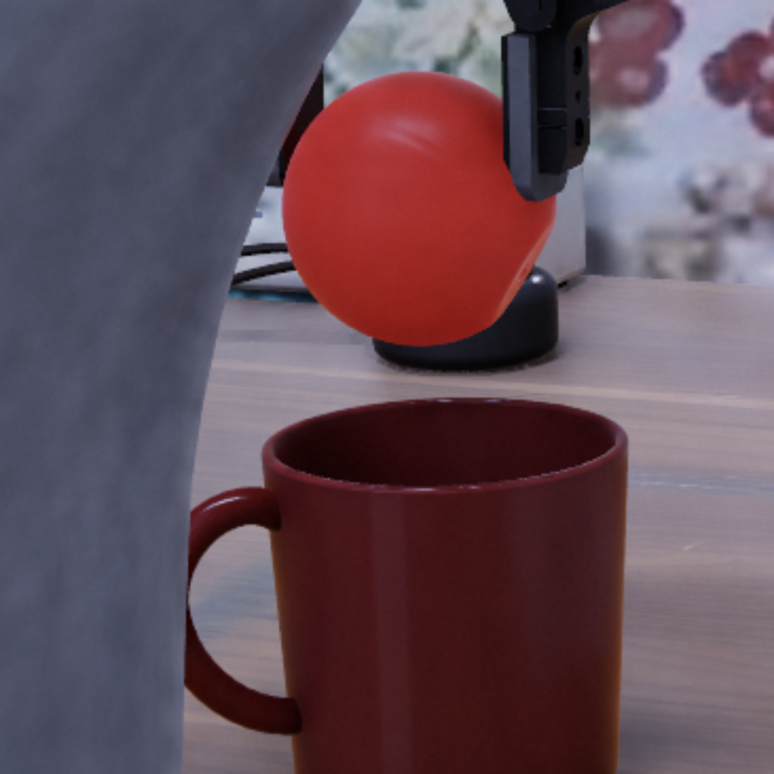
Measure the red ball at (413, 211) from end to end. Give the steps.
Actual span ≈ 6.2 cm
Edge pixels: (347, 91), (480, 331)
Span in the image = √((480 - 347)² + (331 - 91)²) = 274 px
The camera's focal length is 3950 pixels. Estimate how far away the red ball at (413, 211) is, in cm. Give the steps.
Distance = focal length · actual span / span in the image = 3950 · 6.2 / 274 = 89.4 cm
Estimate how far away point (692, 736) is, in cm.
95.7
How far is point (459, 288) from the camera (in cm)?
87.5
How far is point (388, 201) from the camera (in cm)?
86.7
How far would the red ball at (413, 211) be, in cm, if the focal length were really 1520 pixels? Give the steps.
Distance = focal length · actual span / span in the image = 1520 · 6.2 / 274 = 34.4 cm
